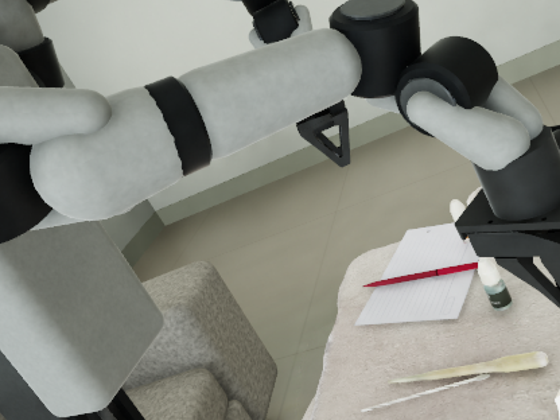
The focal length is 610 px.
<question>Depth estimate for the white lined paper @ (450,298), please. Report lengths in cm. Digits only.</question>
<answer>69.1</answer>
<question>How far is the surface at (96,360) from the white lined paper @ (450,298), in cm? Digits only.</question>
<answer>41.0</answer>
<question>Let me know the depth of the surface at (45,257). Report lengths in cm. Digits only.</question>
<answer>67.9</answer>
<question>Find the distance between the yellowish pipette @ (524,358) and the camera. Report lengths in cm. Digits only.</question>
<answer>54.2</answer>
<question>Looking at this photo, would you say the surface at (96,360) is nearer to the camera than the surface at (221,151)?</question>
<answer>No</answer>
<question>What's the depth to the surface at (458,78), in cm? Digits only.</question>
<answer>38.9</answer>
